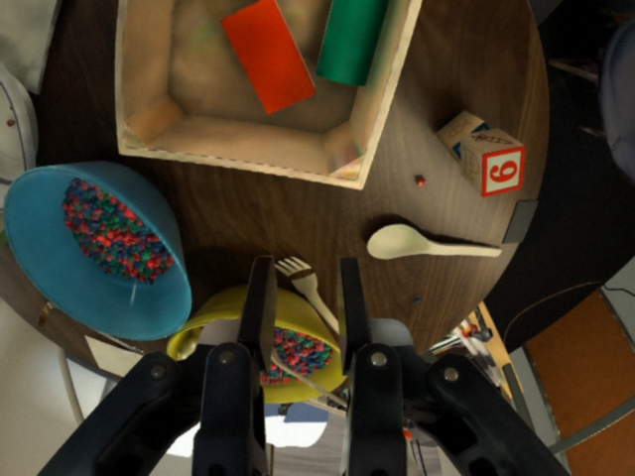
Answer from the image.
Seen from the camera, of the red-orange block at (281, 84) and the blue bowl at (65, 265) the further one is the blue bowl.
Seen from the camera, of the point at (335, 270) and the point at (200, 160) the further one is the point at (335, 270).
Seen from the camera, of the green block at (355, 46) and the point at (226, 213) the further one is the point at (226, 213).
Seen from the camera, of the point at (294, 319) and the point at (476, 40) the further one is the point at (294, 319).
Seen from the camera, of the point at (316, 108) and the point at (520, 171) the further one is the point at (316, 108).
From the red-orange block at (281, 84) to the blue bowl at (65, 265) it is 25.6 centimetres.
